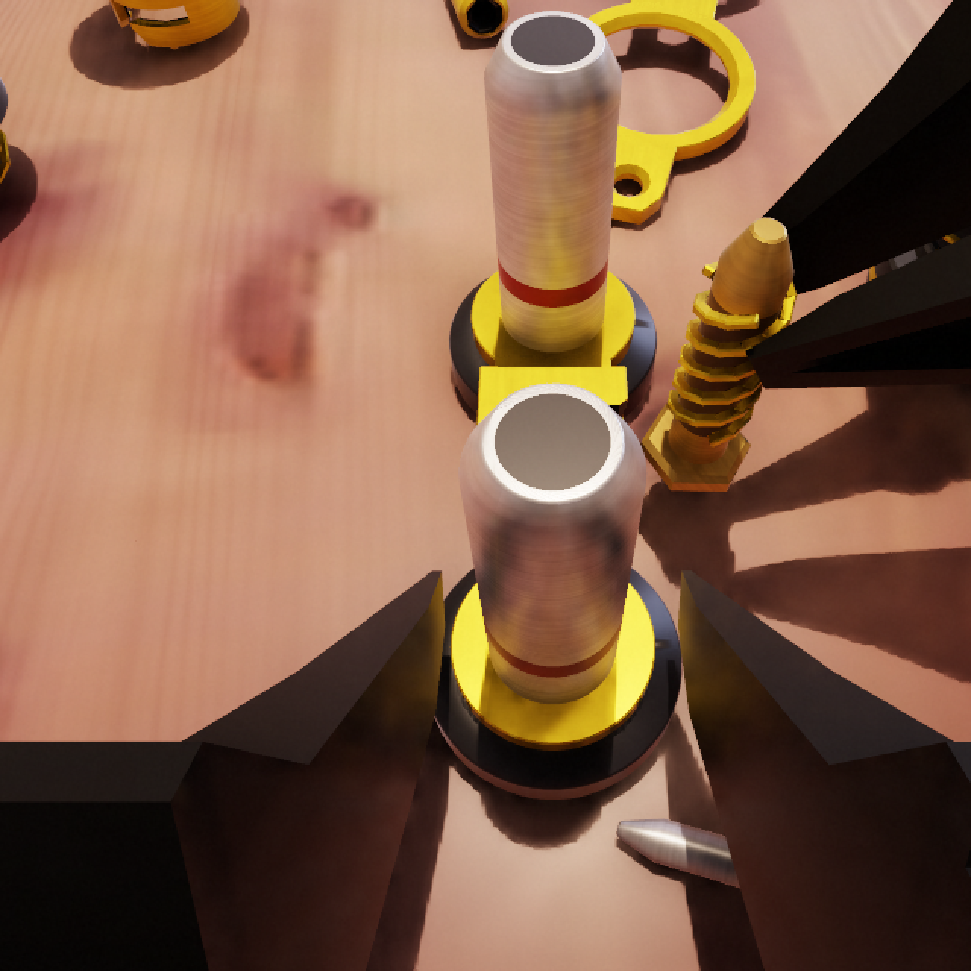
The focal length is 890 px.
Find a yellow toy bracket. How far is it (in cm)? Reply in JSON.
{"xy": [578, 645], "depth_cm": 12.4}
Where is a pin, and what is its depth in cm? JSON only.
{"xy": [688, 841], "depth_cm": 14.3}
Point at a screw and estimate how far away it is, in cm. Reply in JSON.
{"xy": [691, 439], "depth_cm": 15.7}
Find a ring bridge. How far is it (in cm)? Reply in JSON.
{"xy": [657, 161], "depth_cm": 22.7}
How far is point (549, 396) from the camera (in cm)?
10.2
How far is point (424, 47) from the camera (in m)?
0.27
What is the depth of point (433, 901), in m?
0.15
